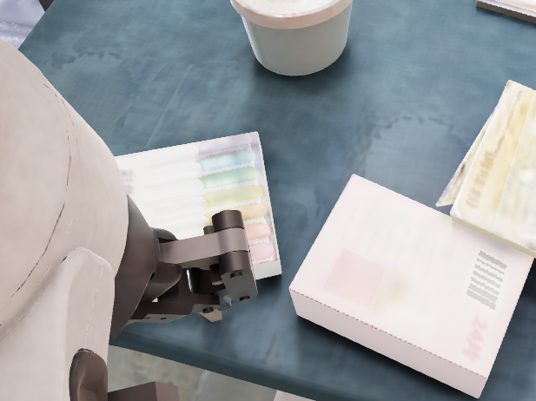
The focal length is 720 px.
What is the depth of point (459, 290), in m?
0.33
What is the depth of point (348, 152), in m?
0.43
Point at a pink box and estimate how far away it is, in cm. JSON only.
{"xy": [381, 239], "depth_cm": 34.9}
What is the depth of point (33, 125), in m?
0.16
